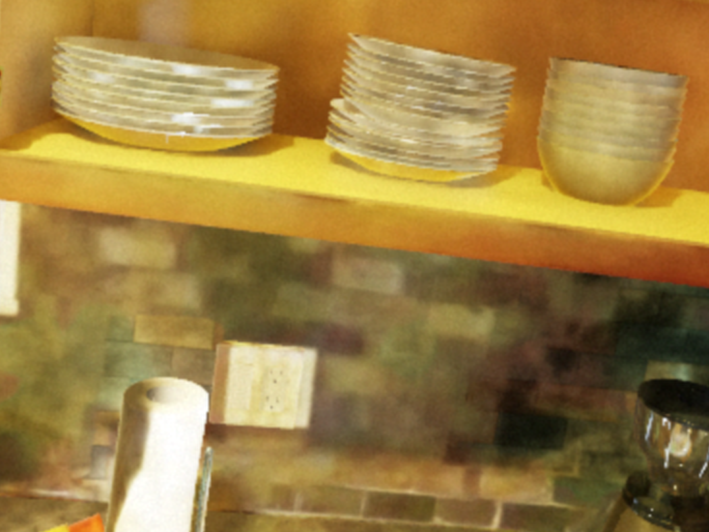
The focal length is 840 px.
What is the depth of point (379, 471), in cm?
119.3
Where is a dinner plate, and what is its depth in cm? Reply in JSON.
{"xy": [167, 107], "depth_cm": 80.6}
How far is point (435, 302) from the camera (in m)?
1.150
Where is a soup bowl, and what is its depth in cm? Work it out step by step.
Location: (644, 118)
Opposite edges: (543, 104), (678, 125)
Apparent size = √((678 − 543)² + (125 − 104)²) = 137 px
Actual size ≈ 14.8 cm
Depth = focal length × actual size / apparent size = 840 × 14.8 / 137 = 90.7 cm
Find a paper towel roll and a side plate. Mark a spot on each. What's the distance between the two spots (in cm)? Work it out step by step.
Paper towel roll: at (134, 525), depth ≈ 87.6 cm
Side plate: at (400, 80), depth ≈ 85.2 cm
Difference in the image plane ≈ 53.5 cm
Depth difference = 87.6 − 85.2 = 2.4 cm
Total distance = √(difference in the image plane² + depth difference²) = √(53.5² + 2.4²) = 53.6 cm
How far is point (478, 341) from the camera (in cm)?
117.0
